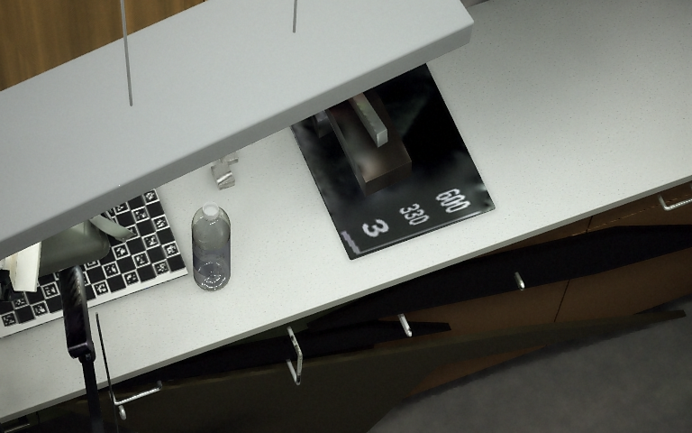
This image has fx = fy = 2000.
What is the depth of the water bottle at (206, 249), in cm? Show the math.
Physical size ≈ 7.1 cm
Endpoints: (192, 249), (230, 249)
Size in the image = 230 − 192 = 38 px
Depth = focal length × physical size ÷ size in the image = 2000 × 7.1 ÷ 38 = 373.7 cm
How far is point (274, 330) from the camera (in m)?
3.955
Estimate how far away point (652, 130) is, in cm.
409.0
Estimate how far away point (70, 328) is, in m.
3.359
